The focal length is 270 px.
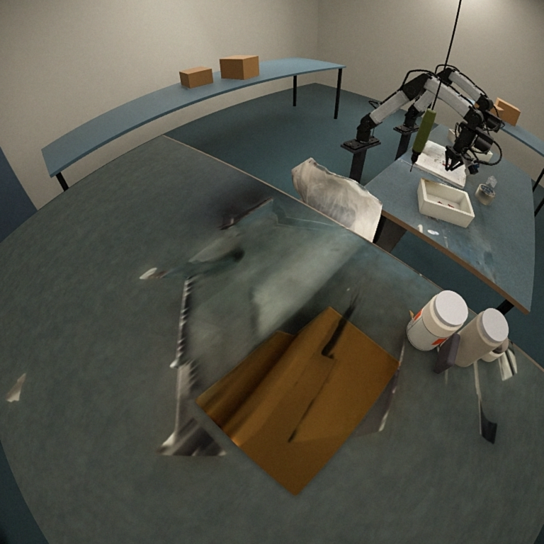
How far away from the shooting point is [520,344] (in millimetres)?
1217

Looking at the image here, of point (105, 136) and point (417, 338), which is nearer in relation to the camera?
point (417, 338)

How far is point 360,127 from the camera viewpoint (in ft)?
3.278

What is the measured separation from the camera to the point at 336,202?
833mm

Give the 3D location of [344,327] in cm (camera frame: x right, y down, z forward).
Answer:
(16.0, 12.3, 57.6)

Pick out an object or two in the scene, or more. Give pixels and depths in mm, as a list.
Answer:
- dark flat block (446, 362): 452 mm
- grey plastic jar (482, 335): 413 mm
- brown cardboard (310, 383): 504 mm
- white bin (446, 193): 848 mm

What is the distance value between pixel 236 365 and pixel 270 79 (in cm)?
234.7

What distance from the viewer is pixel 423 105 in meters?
1.064

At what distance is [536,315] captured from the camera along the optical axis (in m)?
1.324

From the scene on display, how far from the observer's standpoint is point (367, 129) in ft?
3.248

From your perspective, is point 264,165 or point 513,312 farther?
point 264,165

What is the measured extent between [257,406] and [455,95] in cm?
110.2

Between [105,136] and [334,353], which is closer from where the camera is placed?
[334,353]

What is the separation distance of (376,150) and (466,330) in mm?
2638

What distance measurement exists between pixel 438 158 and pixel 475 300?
1.001 m

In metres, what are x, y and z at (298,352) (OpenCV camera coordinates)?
(0.055, 0.167, 0.545)

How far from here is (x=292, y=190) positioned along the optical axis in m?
2.106

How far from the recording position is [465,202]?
2.639 ft
